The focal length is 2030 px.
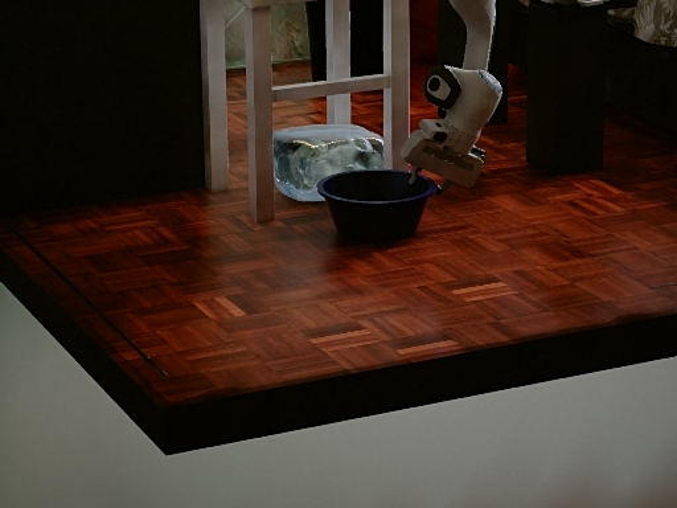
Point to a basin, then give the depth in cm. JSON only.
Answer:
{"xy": [378, 220], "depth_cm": 447.6}

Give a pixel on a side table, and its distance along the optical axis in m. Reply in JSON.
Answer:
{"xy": [390, 80], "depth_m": 4.704}

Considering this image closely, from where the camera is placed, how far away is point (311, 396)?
3.776 meters

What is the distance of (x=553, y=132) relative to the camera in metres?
4.964

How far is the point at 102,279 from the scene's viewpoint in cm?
430.0

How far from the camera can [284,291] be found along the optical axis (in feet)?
13.833

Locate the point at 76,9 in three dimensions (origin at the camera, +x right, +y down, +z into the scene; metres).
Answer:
(-0.603, -0.561, 4.671)

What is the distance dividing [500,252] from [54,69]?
112.0 cm

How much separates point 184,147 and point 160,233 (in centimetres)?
35.7

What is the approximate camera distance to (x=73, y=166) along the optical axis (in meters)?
4.777

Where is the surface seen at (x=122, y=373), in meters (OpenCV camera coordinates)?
(-0.410, 0.227, 3.853)

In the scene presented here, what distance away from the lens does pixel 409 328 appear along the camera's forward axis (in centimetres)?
400.2

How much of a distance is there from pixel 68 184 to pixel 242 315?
2.881 feet

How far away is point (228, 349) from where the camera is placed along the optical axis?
390.3 centimetres

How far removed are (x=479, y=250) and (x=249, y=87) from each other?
2.100ft

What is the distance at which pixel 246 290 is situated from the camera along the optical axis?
422.7cm

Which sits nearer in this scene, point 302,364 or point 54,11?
point 302,364

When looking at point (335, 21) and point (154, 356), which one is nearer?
point (154, 356)

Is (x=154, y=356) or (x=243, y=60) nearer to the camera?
(x=154, y=356)
